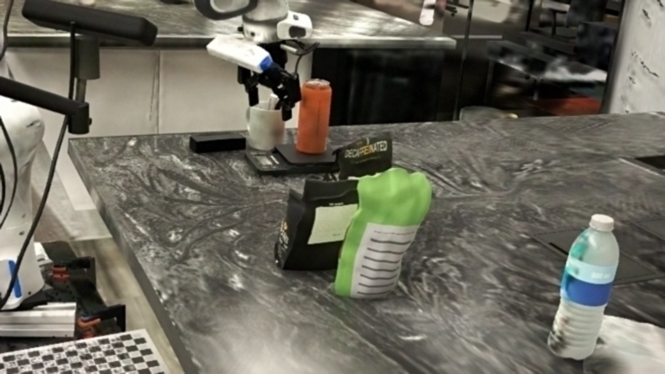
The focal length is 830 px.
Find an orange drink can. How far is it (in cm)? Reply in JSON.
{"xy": [318, 122], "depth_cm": 176.3}
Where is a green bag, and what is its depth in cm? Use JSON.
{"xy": [403, 209], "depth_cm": 120.3}
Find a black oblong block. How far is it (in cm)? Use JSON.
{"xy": [235, 138], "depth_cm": 186.4}
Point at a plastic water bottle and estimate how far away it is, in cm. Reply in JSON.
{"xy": [565, 339], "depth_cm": 113.0}
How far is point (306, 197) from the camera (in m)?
1.199
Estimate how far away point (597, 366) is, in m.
1.112
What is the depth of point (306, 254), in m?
1.289
